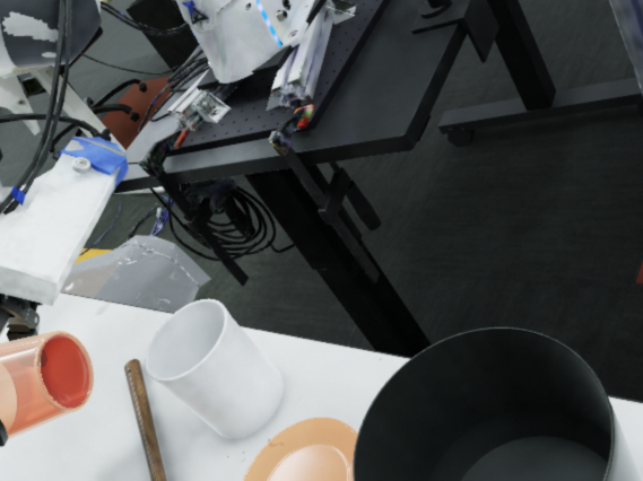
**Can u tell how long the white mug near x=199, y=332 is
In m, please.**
0.106 meters or so.

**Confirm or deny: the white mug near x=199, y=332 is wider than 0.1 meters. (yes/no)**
No

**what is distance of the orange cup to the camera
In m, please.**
I'd say 0.520 meters.

